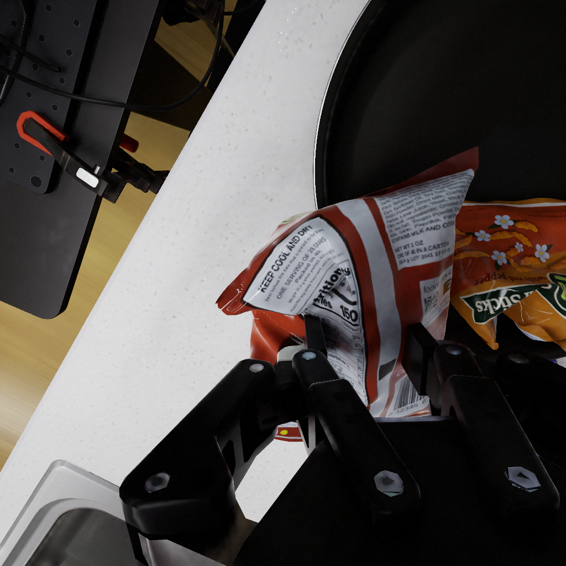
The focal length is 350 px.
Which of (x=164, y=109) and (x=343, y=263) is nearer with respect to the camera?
(x=343, y=263)

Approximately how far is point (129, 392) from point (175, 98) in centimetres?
52.7

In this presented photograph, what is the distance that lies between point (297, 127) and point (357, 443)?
244 millimetres

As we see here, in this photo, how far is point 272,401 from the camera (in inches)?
4.51

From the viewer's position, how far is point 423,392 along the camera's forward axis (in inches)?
5.22

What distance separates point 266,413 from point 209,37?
116.1 cm

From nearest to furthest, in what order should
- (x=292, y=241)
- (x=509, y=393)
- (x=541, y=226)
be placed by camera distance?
(x=509, y=393) < (x=292, y=241) < (x=541, y=226)

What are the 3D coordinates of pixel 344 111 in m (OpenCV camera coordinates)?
(0.045, -0.124, 0.252)

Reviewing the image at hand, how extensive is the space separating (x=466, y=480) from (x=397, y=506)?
0.022m

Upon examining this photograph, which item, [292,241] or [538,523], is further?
[292,241]

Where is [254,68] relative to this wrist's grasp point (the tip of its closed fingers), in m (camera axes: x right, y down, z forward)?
(-0.056, -0.178, 0.086)

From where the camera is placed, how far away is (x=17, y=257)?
0.397 metres

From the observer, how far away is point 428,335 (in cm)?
13.7

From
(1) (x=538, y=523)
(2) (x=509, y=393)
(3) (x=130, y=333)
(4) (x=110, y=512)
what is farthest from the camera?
(4) (x=110, y=512)

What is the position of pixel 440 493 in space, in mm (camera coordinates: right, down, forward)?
(32, 43, 71)

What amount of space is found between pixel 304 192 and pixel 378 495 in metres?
0.244

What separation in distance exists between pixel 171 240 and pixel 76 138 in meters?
0.170

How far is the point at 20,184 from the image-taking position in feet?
1.174

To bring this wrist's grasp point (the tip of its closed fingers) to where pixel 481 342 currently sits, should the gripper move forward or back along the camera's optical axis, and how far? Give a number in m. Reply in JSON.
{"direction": "forward", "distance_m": 0.101}

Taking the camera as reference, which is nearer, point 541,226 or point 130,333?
point 541,226

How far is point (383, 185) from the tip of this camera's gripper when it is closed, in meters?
0.151

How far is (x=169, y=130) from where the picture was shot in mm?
1068

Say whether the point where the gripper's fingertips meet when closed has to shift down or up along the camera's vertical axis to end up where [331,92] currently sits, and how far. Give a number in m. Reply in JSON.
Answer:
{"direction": "up", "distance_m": 0.134}

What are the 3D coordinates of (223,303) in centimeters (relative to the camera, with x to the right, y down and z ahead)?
(-2.7, 0.9, 15.5)

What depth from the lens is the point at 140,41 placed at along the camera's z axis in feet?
1.069

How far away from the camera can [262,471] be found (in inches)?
14.72

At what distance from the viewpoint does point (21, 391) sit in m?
1.395
